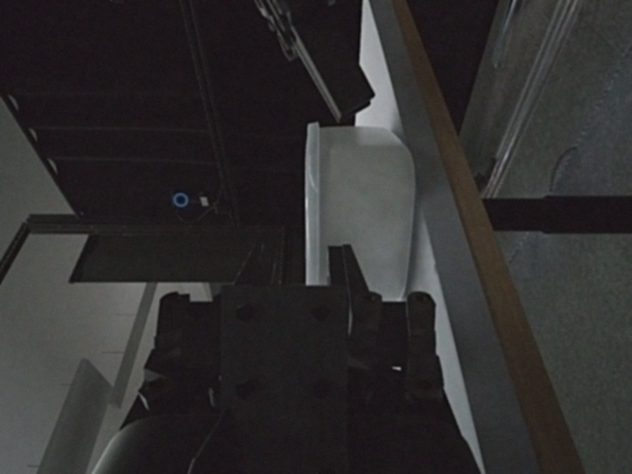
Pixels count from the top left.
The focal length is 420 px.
1. I want to know how far the point at [275, 188] is from the white snap-on lid located at [313, 190]. No need to be exact.
About 1.4m
2. How far does the camera sit from the point at [180, 107]? No need to be exact.
About 1.4m
3. i need the depth for the point at [169, 162]
No need to be exact.
About 1.6m
4. Depth reading at the point at [531, 245]? No need to be exact.
About 1.3m
